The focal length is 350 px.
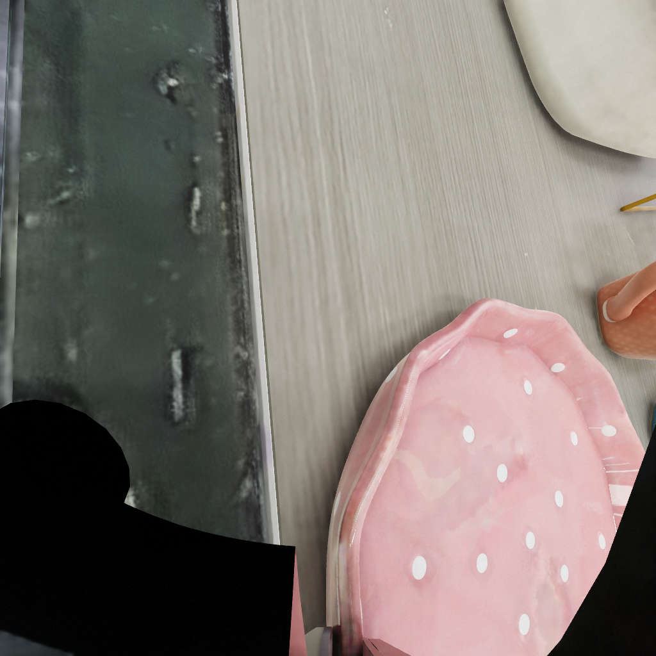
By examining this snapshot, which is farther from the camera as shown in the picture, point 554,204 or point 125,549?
point 554,204

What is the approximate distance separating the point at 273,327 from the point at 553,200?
0.803 ft

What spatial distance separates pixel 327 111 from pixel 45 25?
91mm

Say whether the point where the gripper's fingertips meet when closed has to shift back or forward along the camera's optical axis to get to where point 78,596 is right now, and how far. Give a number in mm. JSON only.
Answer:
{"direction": "back", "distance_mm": 72}

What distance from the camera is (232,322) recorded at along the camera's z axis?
0.110 m

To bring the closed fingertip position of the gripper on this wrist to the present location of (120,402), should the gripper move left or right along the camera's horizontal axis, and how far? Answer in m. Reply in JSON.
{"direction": "left", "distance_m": 0.059}

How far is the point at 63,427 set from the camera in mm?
15

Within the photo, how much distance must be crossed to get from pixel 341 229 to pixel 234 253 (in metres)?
0.044

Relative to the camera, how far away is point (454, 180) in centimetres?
18.5

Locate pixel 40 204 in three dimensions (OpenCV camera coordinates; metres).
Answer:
(-0.073, -0.031, 0.089)

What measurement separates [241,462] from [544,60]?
1.050 feet

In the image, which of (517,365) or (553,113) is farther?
(553,113)

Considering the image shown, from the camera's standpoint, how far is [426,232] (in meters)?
0.164

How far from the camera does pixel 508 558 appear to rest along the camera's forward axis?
13.6 cm

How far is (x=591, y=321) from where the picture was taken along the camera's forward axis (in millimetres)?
246

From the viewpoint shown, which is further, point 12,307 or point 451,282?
point 451,282

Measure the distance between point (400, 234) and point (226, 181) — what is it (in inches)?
2.98

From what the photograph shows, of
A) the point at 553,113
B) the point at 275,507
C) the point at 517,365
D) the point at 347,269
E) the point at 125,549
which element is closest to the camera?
the point at 125,549

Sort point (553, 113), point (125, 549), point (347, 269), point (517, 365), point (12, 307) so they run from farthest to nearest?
point (553, 113) → point (517, 365) → point (347, 269) → point (12, 307) → point (125, 549)

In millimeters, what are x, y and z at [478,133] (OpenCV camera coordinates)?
(90, -116, 209)

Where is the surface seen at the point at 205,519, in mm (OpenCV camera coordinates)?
(-33, 52, 95)

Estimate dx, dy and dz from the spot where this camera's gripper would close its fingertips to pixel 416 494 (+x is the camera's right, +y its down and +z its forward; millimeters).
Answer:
(25, -17, 31)

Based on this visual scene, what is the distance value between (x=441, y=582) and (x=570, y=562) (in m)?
0.085

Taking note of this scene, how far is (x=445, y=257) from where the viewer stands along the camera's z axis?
168 mm

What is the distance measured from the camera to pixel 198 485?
0.096 metres

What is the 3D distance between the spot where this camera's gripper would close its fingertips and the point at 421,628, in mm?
38

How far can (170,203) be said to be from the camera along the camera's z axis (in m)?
0.107
